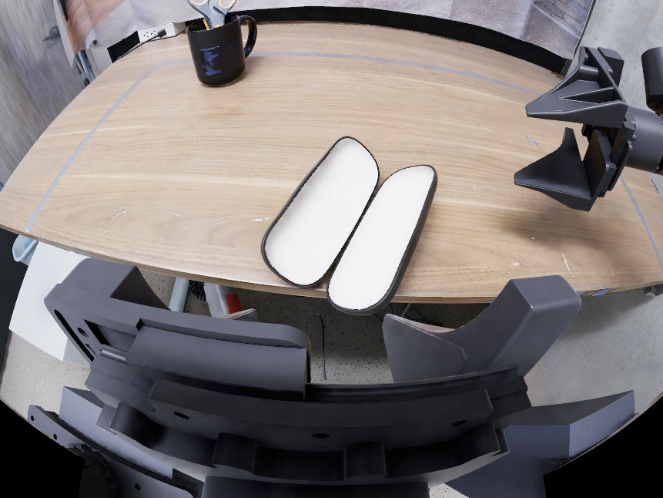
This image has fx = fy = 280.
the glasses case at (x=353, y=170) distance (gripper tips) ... 17.4 cm.
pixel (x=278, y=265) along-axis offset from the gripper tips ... 6.6 cm.
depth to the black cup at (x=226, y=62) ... 39.4 cm.
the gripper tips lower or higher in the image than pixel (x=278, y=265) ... Lower.
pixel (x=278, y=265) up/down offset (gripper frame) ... 1.4 cm down.
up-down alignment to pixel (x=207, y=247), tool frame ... 2.2 cm down.
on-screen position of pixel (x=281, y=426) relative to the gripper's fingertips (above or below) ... Below.
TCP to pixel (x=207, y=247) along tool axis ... 9.7 cm.
